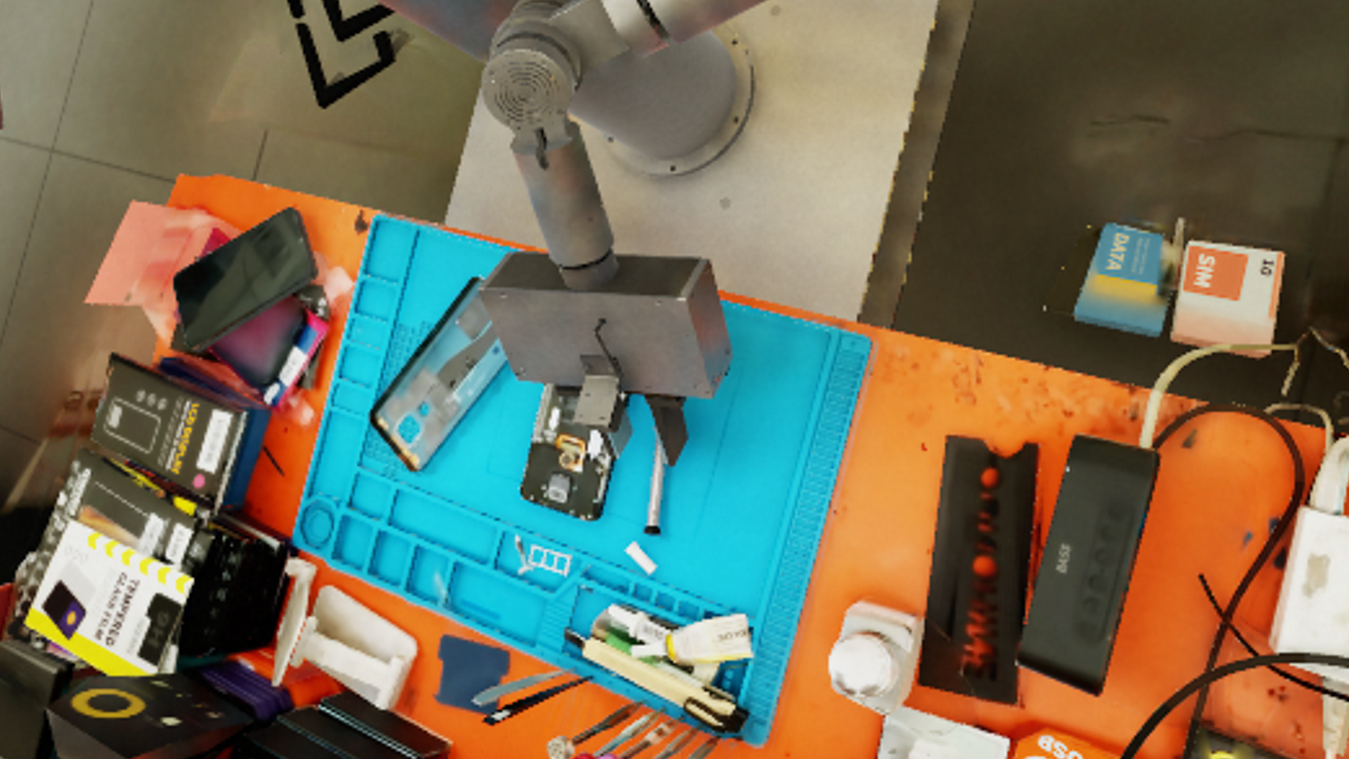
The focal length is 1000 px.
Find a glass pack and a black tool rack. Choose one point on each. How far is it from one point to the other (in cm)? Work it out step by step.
Glass pack: at (89, 576), depth ~ 84.2 cm
Black tool rack: at (980, 633), depth ~ 66.1 cm
Difference in the image plane ~ 70.1 cm
Depth difference = 84.2 - 66.1 = 18.1 cm
Distance = sqrt(difference in the image plane**2 + depth difference**2) = sqrt(70.1**2 + 18.1**2) = 72.4 cm
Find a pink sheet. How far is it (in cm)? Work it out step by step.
Location: (135, 281)
Edges: (142, 306), (190, 209)
Span in the image = sqrt((190 - 142)**2 + (306 - 209)**2) = 108 px
True span ~ 11.0 cm
Depth = focal length * true span / span in the image = 1000 * 11.0 / 108 = 101.9 cm
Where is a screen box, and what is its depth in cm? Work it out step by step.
Location: (146, 405)
Edges: (147, 468), (186, 386)
Span in the image = sqrt((186 - 147)**2 + (468 - 386)**2) = 91 px
True span ~ 8.3 cm
Depth = focal length * true span / span in the image = 1000 * 8.3 / 91 = 91.2 cm
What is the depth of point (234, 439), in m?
0.861
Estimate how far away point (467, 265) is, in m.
0.853
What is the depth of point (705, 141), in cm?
109.2
